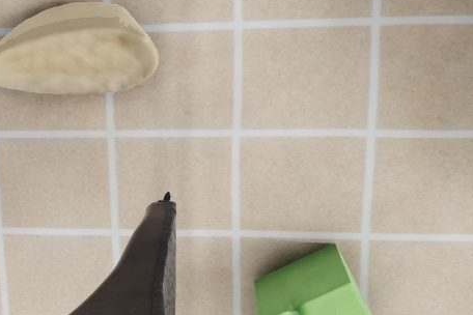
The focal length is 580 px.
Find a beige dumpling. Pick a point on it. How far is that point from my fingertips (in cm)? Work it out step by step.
Where the fingertips would meet: at (373, 233), depth ≈ 12.2 cm
Beige dumpling: at (70, 49), depth ≈ 19.2 cm
Forward = object depth − fingertip depth = 19.2 − 12.2 = 7.0 cm
Right of the fingertips ≈ -7.4 cm
Down from the fingertips ≈ -4.9 cm
Straight-line distance = √(forward² + right² + down²) = √(7.0² + (-7.4)² + (-4.9)²) = 11.3 cm
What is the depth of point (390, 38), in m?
0.202
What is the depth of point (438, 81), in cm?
20.2
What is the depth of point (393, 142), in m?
0.207
